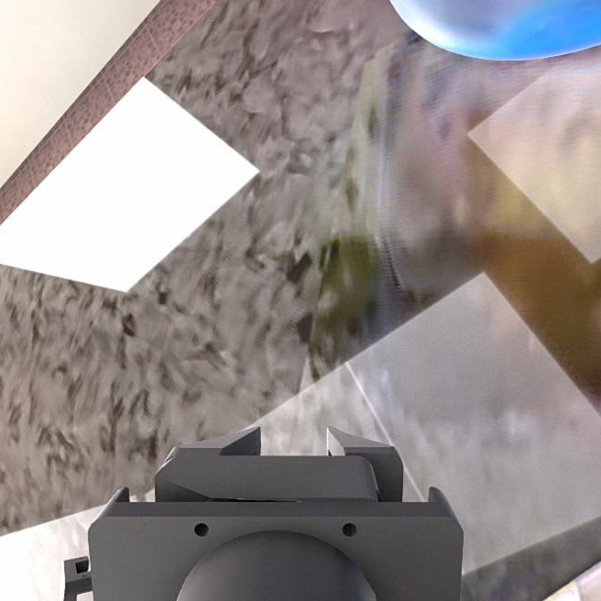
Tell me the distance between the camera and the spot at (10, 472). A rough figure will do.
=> 47 cm
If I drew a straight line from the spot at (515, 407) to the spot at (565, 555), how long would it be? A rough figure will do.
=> 8 cm
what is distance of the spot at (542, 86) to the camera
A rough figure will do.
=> 26 cm
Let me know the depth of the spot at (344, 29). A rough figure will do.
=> 35 cm
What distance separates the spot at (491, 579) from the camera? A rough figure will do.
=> 23 cm
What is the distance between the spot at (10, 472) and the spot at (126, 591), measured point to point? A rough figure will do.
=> 48 cm
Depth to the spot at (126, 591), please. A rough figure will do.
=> 11 cm
